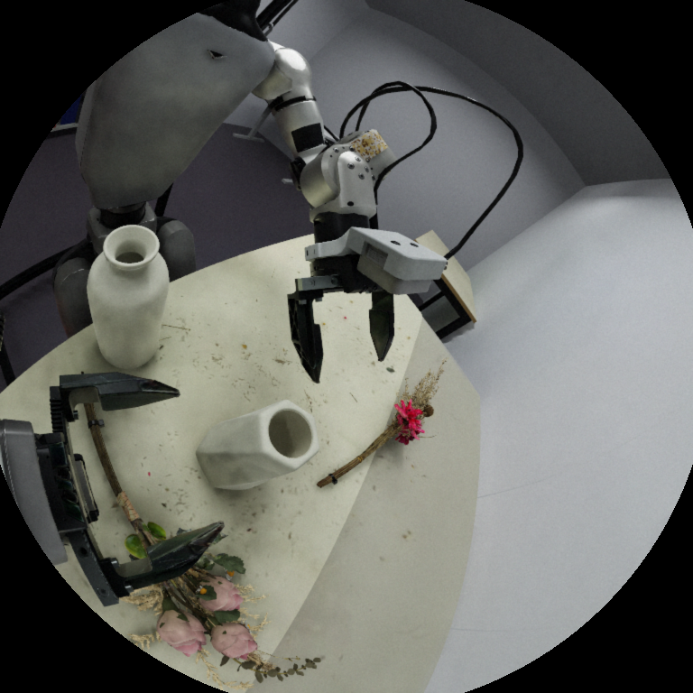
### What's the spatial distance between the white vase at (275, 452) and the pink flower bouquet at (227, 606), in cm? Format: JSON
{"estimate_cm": 16.8}

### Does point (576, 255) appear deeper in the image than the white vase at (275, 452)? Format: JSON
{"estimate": true}

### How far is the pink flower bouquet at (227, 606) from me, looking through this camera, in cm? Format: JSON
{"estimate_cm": 11.1}

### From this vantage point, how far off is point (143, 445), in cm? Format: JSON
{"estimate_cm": 17.3}

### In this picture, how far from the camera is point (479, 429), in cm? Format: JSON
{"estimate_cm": 70.9}

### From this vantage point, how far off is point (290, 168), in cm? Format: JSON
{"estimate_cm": 29.5}

